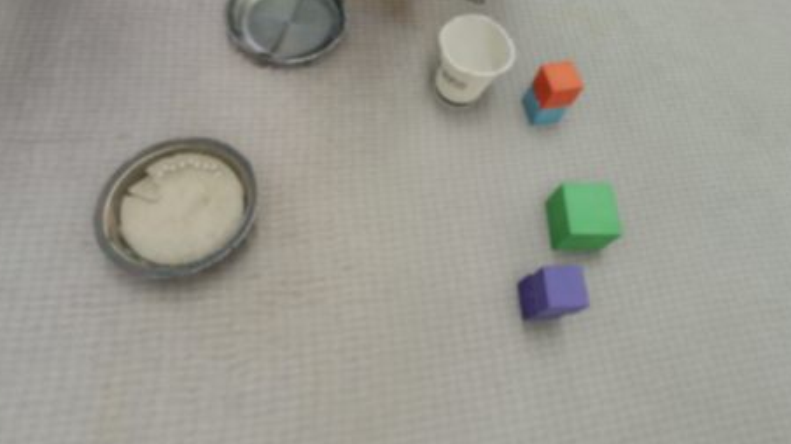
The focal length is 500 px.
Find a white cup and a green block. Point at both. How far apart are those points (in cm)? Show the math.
White cup: at (487, 46), depth ≈ 54.7 cm
Green block: at (567, 208), depth ≈ 47.0 cm
Offset in the image plane ≈ 18.3 cm
Depth offset = 54.7 − 47.0 = 7.7 cm
Distance = √(offset in the image plane² + depth offset²) = √(18.3² + 7.7²) = 19.9 cm
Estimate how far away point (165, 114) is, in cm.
52.4
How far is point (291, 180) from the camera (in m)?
0.51
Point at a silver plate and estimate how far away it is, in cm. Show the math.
Location: (266, 0)
Edges: (224, 14), (347, 14)
Apparent size = 347 − 224 = 123 px
Real size ≈ 14.0 cm
Distance = focal length × real size / apparent size = 500 × 14.0 / 123 = 56.9 cm
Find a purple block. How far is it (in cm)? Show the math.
Location: (566, 284)
Edges: (532, 290), (585, 290)
Apparent size = 585 − 532 = 53 px
Real size ≈ 4.5 cm
Distance = focal length × real size / apparent size = 500 × 4.5 / 53 = 42.5 cm
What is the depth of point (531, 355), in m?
0.46
